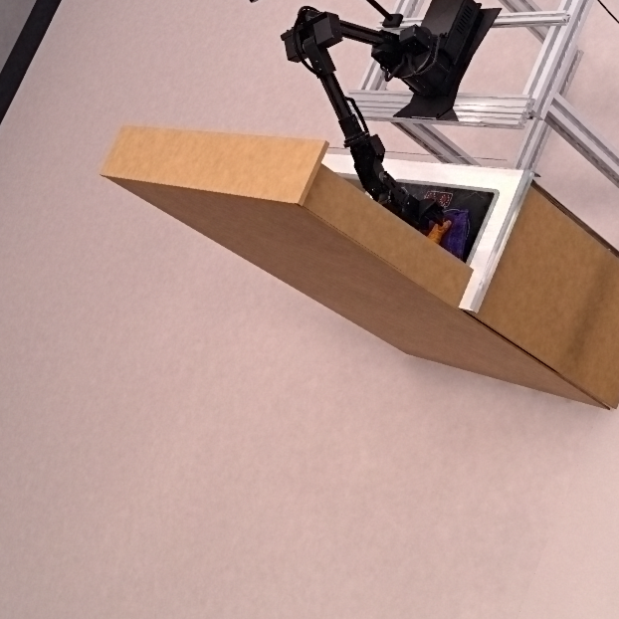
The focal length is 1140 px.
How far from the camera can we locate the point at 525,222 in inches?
81.15

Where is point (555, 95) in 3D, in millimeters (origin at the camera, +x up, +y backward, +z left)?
(387, -2061, -444)

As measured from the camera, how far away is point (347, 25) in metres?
1.991

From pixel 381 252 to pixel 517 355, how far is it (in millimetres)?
459

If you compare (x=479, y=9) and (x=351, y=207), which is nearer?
(x=351, y=207)

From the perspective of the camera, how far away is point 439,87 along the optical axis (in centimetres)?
214.6

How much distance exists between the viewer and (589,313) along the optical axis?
222.2cm

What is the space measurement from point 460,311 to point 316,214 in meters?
0.382

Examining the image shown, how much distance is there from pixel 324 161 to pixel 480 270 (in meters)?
0.567

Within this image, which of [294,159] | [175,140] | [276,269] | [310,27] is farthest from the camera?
[276,269]

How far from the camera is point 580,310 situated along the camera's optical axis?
7.229 ft

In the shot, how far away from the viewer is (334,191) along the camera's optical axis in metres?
1.789

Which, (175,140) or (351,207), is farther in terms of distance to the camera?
(175,140)

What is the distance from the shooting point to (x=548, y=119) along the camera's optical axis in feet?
6.889

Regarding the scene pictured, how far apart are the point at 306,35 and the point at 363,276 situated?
438mm

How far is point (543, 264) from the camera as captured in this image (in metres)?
2.112

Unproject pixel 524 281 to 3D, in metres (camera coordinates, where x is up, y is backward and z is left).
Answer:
(0.052, -2.086, -0.393)

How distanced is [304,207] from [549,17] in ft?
2.144

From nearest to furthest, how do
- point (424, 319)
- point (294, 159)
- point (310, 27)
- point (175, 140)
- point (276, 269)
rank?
point (294, 159), point (310, 27), point (175, 140), point (424, 319), point (276, 269)

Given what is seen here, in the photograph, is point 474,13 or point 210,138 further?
point 474,13

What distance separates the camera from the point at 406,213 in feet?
6.486

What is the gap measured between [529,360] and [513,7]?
92.9 cm

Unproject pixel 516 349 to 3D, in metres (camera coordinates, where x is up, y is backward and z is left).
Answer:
(-0.075, -2.128, -0.386)
